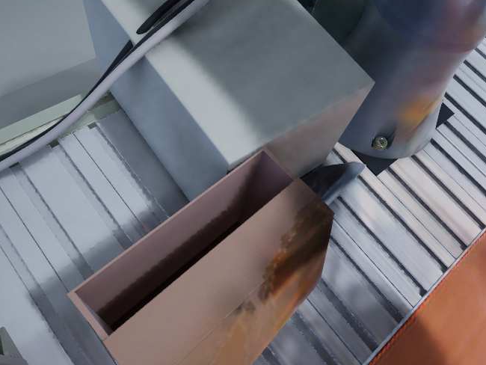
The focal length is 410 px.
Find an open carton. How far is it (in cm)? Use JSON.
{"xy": [236, 280], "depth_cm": 26.9}
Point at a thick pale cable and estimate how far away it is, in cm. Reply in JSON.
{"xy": [138, 51], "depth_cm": 33.6}
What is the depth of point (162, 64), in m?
0.34
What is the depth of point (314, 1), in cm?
61.1
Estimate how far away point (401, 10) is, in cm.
40.4
